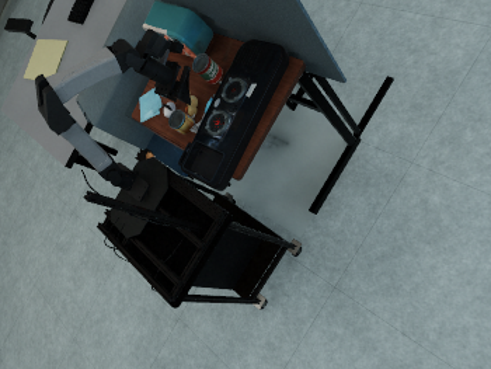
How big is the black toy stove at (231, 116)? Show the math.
True size ≈ 46.7 cm
Opposite edges: (199, 180), (269, 42)
Size in pixels = √((269 − 199)² + (180 − 42)²) = 155 px
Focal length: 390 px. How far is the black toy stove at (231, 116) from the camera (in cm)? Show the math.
Distance from the camera = focal length × true size ÷ size in pixels = 390 × 46.7 ÷ 155 = 117.5 cm
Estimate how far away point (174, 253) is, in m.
1.295
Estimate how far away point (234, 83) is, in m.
1.205
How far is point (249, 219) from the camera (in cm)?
173.6
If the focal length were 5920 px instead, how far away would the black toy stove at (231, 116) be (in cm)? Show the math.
Distance from the camera = focal length × true size ÷ size in pixels = 5920 × 46.7 ÷ 155 = 1783.6 cm
